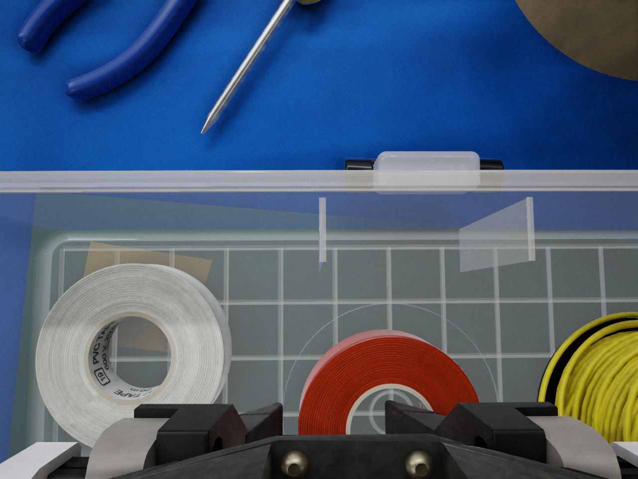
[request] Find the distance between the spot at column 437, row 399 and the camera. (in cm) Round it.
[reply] 17 cm
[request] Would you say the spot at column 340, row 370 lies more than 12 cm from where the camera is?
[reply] yes
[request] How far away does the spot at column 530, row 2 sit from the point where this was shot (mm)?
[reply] 151 mm
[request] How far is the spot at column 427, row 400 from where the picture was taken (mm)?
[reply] 165 mm
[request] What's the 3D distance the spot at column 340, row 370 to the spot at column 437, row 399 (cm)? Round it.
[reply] 4 cm
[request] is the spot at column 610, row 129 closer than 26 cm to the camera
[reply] yes
